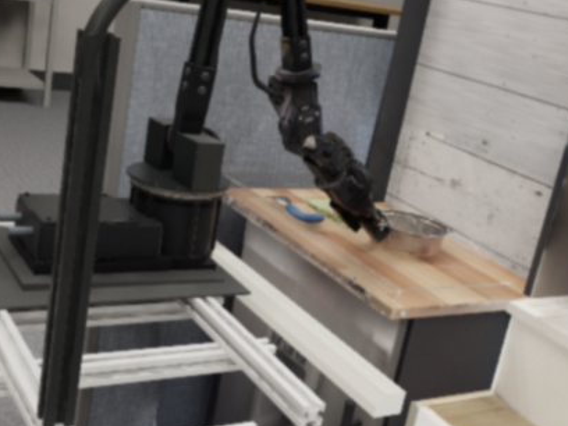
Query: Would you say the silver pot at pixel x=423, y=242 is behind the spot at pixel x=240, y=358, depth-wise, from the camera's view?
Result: Yep
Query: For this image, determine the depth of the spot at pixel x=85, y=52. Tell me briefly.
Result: Roughly 479mm.
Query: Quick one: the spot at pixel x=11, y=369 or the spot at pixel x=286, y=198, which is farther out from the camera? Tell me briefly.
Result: The spot at pixel x=286, y=198, I'd say.
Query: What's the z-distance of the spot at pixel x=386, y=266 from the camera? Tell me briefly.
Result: Around 992mm.
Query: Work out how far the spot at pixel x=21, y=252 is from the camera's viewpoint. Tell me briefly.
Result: Estimated at 791mm.
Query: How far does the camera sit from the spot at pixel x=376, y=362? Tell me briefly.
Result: That's 925mm.
